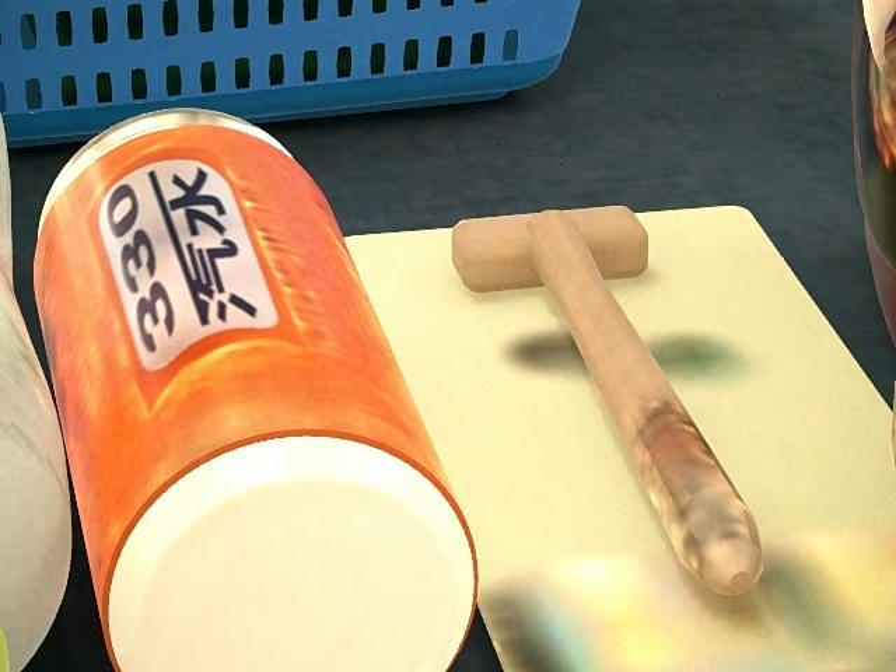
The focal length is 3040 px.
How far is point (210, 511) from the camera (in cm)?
42.9
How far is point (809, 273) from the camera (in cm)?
61.6
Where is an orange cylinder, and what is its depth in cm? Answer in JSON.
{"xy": [184, 273], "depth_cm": 48.3}
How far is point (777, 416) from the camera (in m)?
0.554
